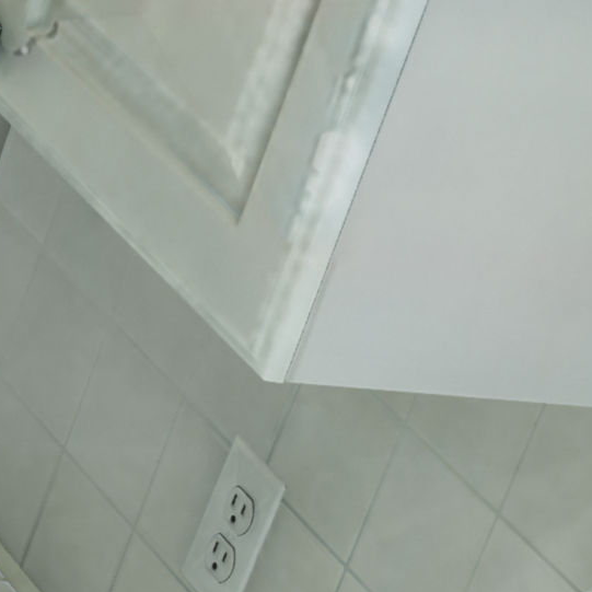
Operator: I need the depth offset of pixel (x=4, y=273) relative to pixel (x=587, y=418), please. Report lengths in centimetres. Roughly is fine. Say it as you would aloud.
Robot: fifty-four centimetres
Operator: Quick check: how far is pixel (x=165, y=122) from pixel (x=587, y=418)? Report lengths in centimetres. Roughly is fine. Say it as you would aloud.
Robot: thirty-four centimetres
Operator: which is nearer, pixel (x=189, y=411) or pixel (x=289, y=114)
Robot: pixel (x=289, y=114)
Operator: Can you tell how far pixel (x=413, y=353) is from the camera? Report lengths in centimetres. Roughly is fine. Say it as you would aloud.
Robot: one hundred seventy-six centimetres
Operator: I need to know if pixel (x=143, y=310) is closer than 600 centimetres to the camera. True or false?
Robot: true
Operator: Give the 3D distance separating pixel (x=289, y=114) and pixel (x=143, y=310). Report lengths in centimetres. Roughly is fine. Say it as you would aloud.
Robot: sixty-seven centimetres
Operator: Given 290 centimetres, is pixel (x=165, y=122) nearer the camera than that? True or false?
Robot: true
